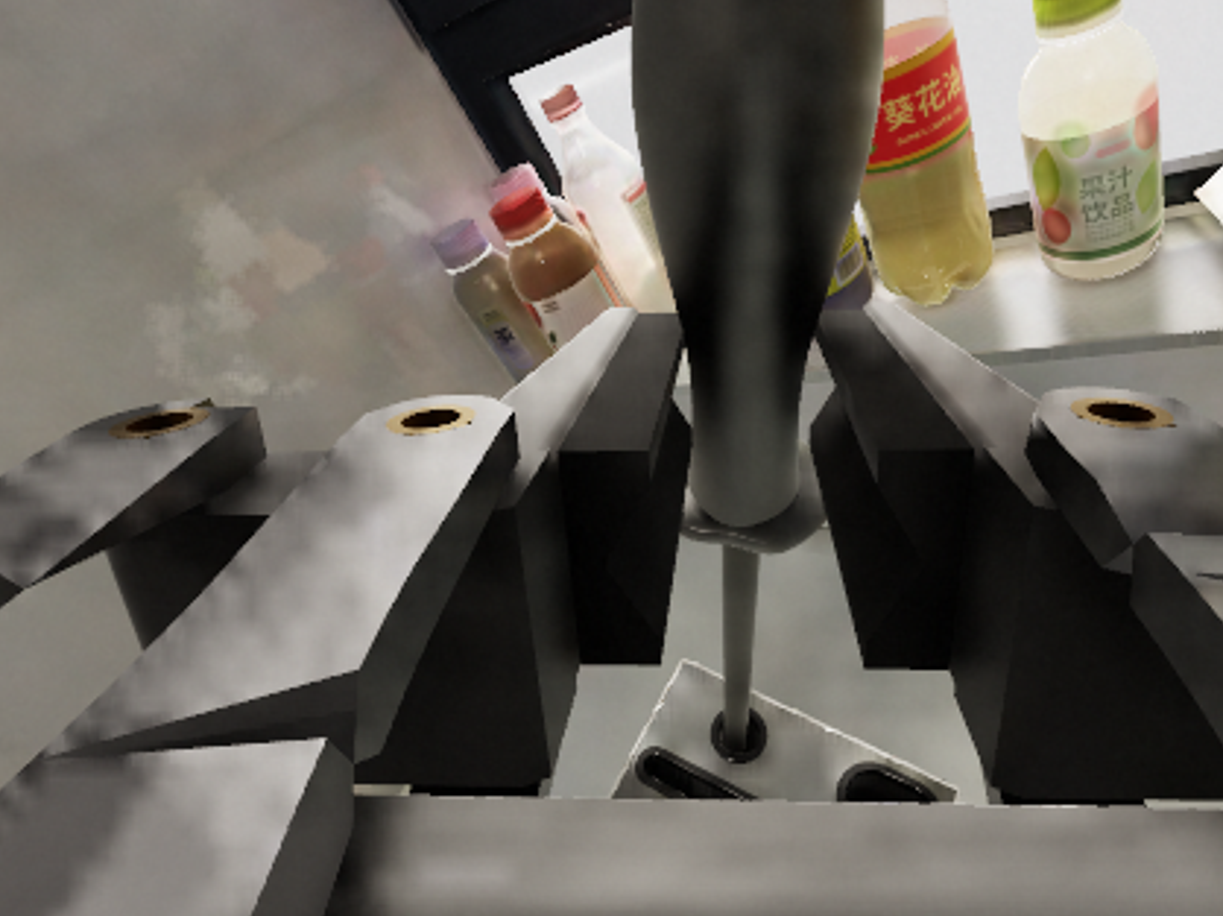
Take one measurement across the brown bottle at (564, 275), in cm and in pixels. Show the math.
Actual size: about 6.6 cm
Edge pixels: (523, 302), (599, 254)
Size in pixels = sqrt((599 - 523)^2 + (302 - 254)^2) = 90 px
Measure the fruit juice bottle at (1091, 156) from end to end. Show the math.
Actual size: about 13.7 cm
Edge pixels: (1085, 32), (1098, 277)
Size in pixels = sqrt((1098 - 1085)^2 + (277 - 32)^2) = 245 px
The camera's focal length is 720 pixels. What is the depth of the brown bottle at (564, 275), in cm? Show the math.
Distance = focal length * actual size / size in pixels = 720 * 6.6 / 90 = 52.8 cm
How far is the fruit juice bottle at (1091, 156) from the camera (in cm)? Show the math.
Distance = focal length * actual size / size in pixels = 720 * 13.7 / 245 = 40.3 cm
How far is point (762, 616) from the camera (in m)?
0.551
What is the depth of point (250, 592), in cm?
3.1
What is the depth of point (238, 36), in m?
0.455
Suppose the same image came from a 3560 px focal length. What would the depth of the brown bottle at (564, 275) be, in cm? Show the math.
Distance = focal length * actual size / size in pixels = 3560 * 6.6 / 90 = 261.1 cm
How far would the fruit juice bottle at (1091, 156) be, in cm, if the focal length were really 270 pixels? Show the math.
Distance = focal length * actual size / size in pixels = 270 * 13.7 / 245 = 15.1 cm
